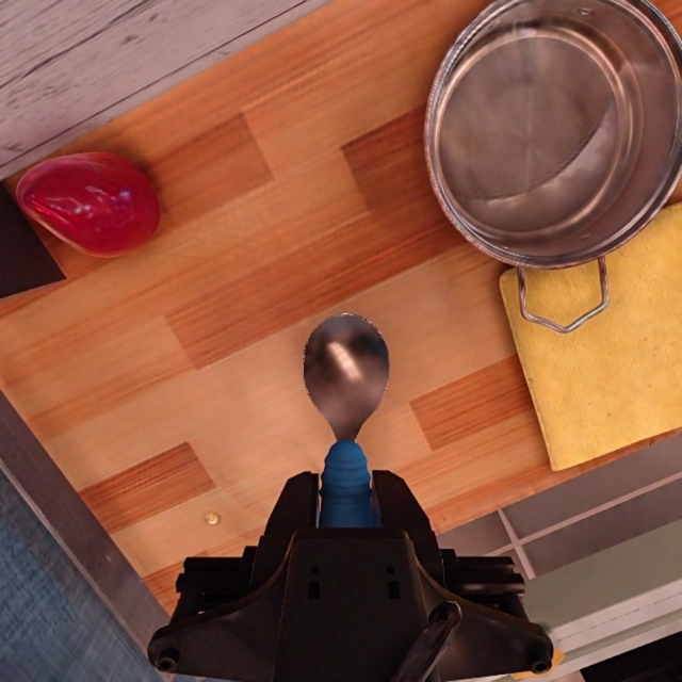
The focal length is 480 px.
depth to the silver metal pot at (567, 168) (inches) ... 8.0
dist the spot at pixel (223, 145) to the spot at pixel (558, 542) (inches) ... 18.8
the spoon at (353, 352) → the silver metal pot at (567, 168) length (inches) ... 4.9
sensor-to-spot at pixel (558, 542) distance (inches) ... 18.7
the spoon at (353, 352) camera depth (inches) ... 6.7
